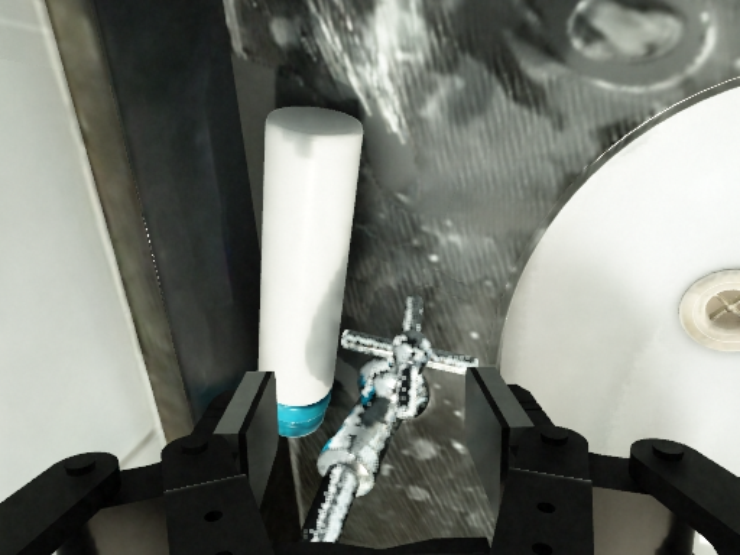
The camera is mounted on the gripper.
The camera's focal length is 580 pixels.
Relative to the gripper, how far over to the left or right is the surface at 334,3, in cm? I'd say 1.3cm left.
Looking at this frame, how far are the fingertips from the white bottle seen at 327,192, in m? About 0.111m from the white bottle seen at 327,192.
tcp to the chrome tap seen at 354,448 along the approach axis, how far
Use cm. Still 9.6cm.
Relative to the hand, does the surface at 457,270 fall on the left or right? Right, judging by the image.
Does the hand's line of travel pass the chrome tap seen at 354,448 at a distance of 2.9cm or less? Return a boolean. False
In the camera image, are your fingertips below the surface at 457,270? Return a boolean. True.
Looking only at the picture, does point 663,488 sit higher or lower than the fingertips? In the picture, point 663,488 appears lower than the fingertips.
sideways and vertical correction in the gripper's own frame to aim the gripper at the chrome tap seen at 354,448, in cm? You'd move 0.5cm left and 6.3cm down.
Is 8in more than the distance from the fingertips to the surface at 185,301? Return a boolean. True
